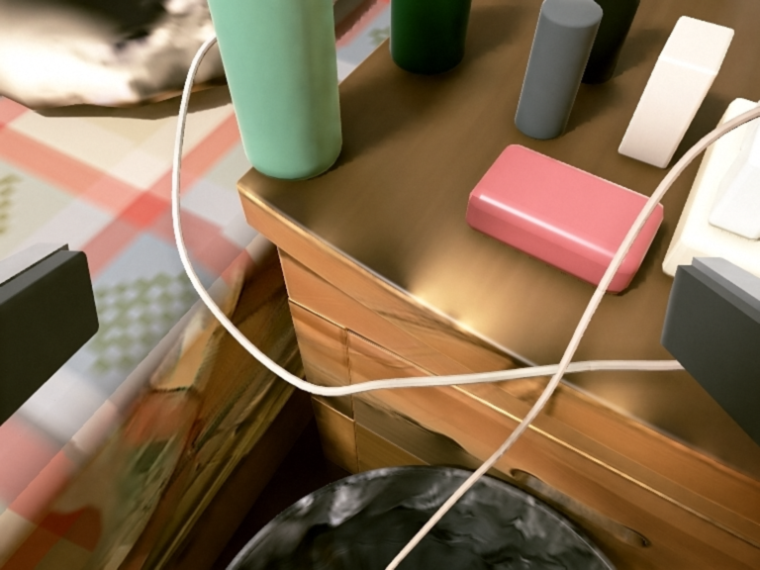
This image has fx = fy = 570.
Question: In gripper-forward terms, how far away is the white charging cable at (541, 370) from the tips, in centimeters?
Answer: Roughly 11.9 centimeters ahead of the tips.

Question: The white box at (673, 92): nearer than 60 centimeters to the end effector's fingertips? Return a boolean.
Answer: true

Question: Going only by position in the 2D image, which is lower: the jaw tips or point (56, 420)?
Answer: Point (56, 420) is lower in the 2D image.

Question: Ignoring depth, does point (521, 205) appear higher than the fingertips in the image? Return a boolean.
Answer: True.

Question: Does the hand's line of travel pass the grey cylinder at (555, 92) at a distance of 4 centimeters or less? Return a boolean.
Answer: false

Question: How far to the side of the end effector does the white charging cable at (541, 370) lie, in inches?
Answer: Just about 2.4 inches right.

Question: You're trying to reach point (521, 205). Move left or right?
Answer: Hmm, right.

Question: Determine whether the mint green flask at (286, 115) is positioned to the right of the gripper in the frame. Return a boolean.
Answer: false

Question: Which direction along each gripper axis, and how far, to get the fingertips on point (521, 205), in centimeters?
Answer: Move 6.0 centimeters right, 2.9 centimeters down and 16.7 centimeters forward.

